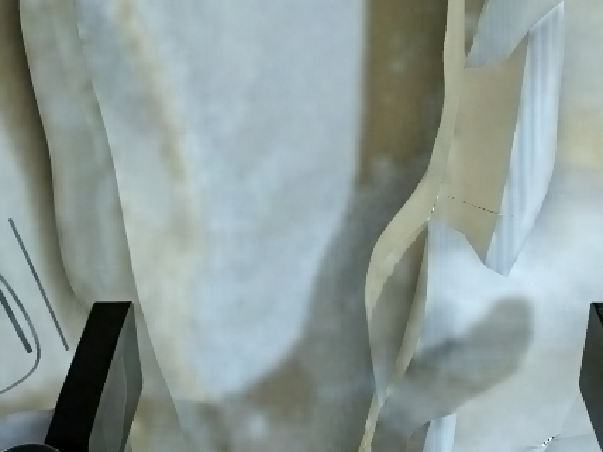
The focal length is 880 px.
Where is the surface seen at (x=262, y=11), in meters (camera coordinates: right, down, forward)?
(-0.008, -0.042, 0.169)

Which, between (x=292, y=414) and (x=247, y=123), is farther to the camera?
(x=292, y=414)

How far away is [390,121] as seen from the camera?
8.01 inches

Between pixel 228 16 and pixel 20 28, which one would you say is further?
pixel 20 28

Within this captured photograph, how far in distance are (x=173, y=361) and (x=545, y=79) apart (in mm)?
110

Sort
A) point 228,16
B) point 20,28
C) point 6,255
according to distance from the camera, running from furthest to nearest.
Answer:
1. point 6,255
2. point 20,28
3. point 228,16

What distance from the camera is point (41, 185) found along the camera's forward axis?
0.244 meters

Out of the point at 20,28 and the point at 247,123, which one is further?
the point at 20,28

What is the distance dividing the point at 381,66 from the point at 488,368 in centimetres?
7.1

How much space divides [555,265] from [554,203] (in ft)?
0.044

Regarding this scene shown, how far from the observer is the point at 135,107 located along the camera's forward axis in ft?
0.565

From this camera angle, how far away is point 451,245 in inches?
7.19

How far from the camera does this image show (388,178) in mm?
212

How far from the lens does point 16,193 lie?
0.243 metres

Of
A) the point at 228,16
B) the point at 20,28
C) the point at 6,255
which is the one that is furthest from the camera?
the point at 6,255

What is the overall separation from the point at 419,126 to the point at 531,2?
57mm

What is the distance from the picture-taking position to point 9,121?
0.232 m

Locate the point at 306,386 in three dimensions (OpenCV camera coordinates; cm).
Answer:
(0.1, 4.2, 23.7)

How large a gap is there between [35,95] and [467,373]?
0.128 metres

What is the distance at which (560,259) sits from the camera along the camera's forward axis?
0.622 ft

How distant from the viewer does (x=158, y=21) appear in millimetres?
154

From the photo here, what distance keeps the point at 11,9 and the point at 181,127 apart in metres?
0.075

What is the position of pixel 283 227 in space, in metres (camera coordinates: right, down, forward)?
(-0.004, 0.000, 0.200)
